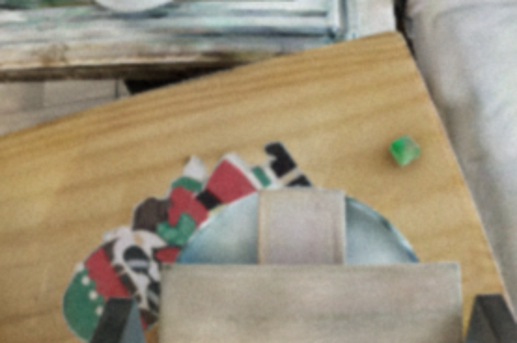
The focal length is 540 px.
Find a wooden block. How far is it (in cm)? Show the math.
Position in the image: (206, 323)
Endpoints: (158, 314), (462, 312)
Apparent size = √((462 − 158)² + (314 − 312)²) = 304 px
Actual size ≈ 7.5 cm
Depth = focal length × actual size / apparent size = 540 × 7.5 / 304 = 13.3 cm
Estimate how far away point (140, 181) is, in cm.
31.7
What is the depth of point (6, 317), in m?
0.287
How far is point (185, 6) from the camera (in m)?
0.591
